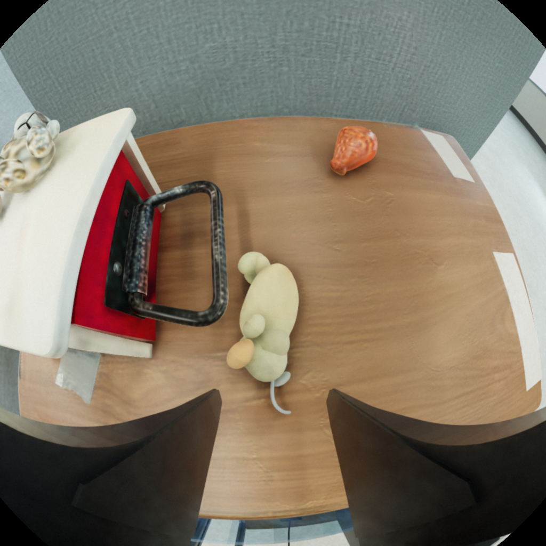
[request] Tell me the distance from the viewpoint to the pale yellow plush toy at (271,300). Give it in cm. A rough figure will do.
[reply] In camera coordinates, the pale yellow plush toy at (271,300) has a depth of 14 centimetres.
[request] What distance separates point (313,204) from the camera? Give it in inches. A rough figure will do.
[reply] From the viewpoint of this photo, point (313,204) is 8 inches away.
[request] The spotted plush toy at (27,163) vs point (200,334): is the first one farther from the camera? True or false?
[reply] false
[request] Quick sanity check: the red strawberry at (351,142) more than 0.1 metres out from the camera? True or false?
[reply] true
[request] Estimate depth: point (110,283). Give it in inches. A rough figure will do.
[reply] The distance from the camera to point (110,283) is 4 inches.
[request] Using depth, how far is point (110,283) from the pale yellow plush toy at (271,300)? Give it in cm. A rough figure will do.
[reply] The pale yellow plush toy at (271,300) lies at a distance from point (110,283) of about 9 centimetres.
